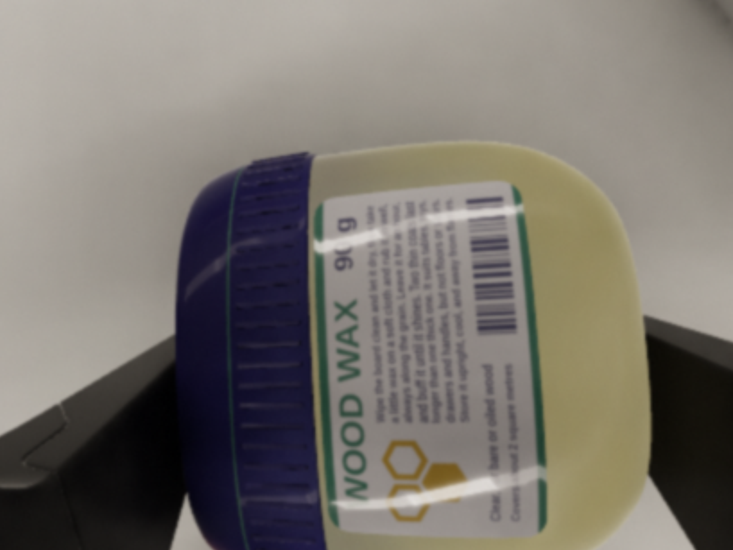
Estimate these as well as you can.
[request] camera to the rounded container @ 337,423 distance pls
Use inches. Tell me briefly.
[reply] Estimated at 3.1 in.
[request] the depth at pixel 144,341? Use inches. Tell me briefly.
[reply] About 5.3 in from the camera.
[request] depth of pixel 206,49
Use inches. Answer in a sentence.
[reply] Pixel 206,49 sits about 5.5 in away.
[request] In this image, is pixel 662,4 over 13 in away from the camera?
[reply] No.
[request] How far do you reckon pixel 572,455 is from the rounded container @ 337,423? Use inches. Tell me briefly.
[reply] Roughly 1.2 in.
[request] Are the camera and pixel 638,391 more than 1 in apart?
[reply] Yes.
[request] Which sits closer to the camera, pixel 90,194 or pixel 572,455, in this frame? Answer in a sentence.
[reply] Pixel 572,455 is nearer.
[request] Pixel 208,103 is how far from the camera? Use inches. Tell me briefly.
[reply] Roughly 5.5 in.
